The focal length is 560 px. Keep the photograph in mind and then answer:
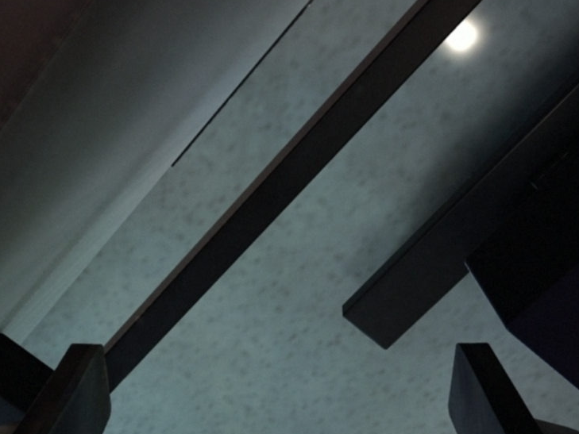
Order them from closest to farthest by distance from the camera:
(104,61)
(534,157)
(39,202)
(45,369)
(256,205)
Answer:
(104,61), (39,202), (256,205), (45,369), (534,157)

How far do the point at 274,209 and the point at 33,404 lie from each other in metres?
0.069

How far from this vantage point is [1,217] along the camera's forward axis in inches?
2.64

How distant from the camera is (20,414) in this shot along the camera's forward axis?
0.548 ft

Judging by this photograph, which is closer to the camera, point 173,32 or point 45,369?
point 173,32

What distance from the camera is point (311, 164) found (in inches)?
5.44

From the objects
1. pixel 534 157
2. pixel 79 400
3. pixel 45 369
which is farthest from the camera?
pixel 534 157

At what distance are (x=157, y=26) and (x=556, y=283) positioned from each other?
473 mm

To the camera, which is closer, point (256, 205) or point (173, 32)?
point (173, 32)

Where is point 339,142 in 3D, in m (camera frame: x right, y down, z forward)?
(0.012, -0.018, 0.136)

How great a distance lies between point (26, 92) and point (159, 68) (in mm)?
42

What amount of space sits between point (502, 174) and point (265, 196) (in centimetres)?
52.9

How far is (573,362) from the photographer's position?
1.603ft

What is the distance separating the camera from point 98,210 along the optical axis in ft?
0.547

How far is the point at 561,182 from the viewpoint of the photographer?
559mm

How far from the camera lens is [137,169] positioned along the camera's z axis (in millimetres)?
177

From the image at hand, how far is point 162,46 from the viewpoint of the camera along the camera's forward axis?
7.4cm

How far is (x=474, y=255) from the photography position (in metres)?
0.603

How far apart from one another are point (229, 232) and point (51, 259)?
0.168 feet

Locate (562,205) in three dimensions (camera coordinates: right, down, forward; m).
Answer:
(0.258, -0.011, 0.530)

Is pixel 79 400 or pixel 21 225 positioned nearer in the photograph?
pixel 21 225

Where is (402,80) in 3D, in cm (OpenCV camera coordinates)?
(2.6, -3.2, 13.1)

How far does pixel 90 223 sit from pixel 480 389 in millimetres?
124
